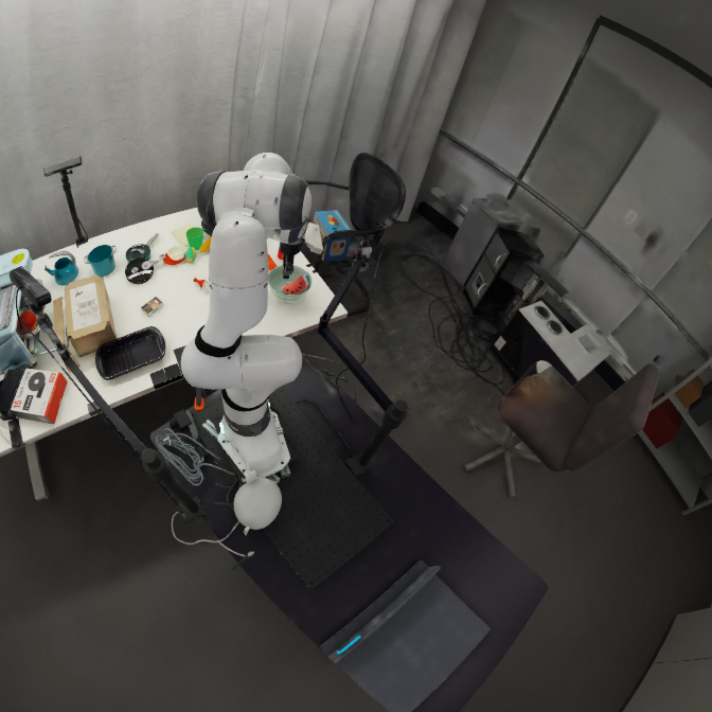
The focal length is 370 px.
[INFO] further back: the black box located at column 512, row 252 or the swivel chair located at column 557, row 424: The black box.
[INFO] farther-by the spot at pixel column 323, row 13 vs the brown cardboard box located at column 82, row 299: 25 cm.
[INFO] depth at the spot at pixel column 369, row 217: 223 cm.
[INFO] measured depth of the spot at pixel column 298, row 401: 114 cm.
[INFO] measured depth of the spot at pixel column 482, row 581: 91 cm.
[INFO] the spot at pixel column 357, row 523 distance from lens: 95 cm.
